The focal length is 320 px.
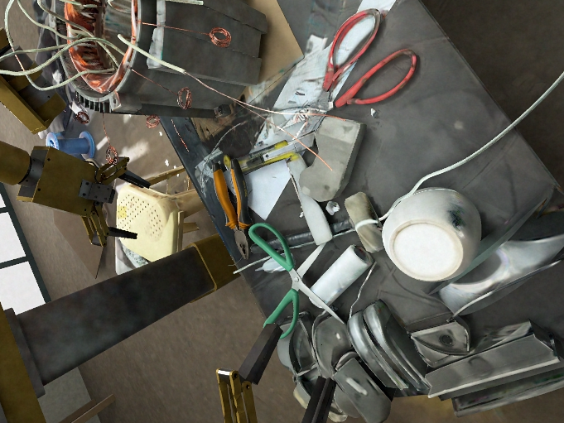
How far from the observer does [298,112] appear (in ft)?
1.661

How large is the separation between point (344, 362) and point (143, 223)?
1.080 m

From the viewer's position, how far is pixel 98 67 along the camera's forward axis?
41.9 cm

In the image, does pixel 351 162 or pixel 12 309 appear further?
pixel 12 309

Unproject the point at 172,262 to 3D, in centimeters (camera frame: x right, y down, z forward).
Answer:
(-30.6, 14.2, 83.9)

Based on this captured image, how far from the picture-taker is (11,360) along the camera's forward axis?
48.3 cm

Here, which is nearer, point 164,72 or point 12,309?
point 164,72

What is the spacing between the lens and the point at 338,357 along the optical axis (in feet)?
1.680

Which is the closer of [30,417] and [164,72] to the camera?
[164,72]

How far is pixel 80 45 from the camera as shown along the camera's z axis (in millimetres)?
412

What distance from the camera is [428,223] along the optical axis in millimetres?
348

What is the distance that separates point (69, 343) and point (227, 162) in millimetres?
474

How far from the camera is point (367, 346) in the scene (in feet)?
1.559

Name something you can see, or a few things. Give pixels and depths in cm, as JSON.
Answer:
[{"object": "green handled scissors", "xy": [295, 274], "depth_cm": 52.9}, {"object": "grey block", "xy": [340, 155], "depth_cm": 45.6}, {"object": "small grey bracket", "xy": [429, 337], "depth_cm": 46.1}, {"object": "long grey channel", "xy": [527, 363], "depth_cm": 38.7}, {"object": "red handled scissors", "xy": [330, 74], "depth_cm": 46.3}, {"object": "white upturned mug", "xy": [420, 237], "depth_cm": 35.6}]

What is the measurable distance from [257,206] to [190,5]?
0.330 meters

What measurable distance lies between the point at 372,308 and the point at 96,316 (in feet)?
1.814

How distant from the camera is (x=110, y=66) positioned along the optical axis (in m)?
0.444

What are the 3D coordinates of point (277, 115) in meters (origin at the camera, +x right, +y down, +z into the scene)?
(-0.011, -0.159, 0.524)
